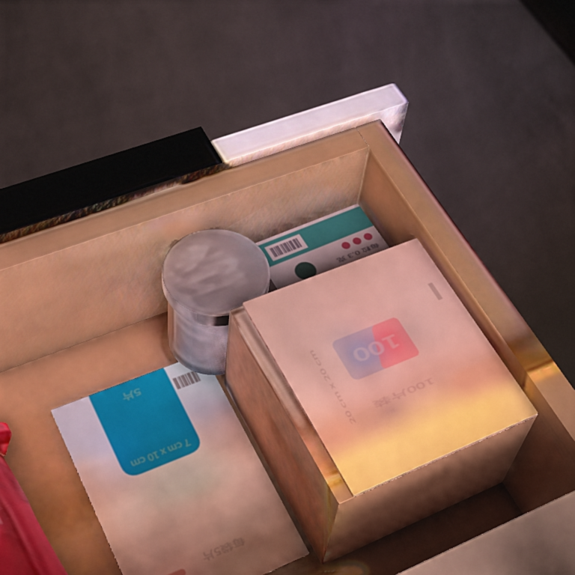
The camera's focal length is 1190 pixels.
The actual distance between the pink box at pixel (x=386, y=400) and the spot at pixel (x=159, y=220) is close to 16.6 centimeters.
The camera's distance to the spot at pixel (x=159, y=220) comes out to 67.9 centimeters.
The pink box at pixel (x=386, y=400) lies at roughly 63.6 centimeters from the camera.
From the camera's viewpoint, the farther of the spot at pixel (x=133, y=110) and the spot at pixel (x=481, y=266) is the spot at pixel (x=133, y=110).
Of the two, the spot at pixel (x=289, y=439) and the spot at pixel (x=573, y=90), the one nearest the camera is the spot at pixel (x=289, y=439).
The spot at pixel (x=573, y=90) and the spot at pixel (x=200, y=350) are 149.4 centimeters apart.
As the crow flies, the spot at pixel (x=133, y=110) to the spot at pixel (x=381, y=145) is 127.0 centimeters.
The estimated depth of the spot at pixel (x=381, y=145) from the camera is 72.2 centimeters.
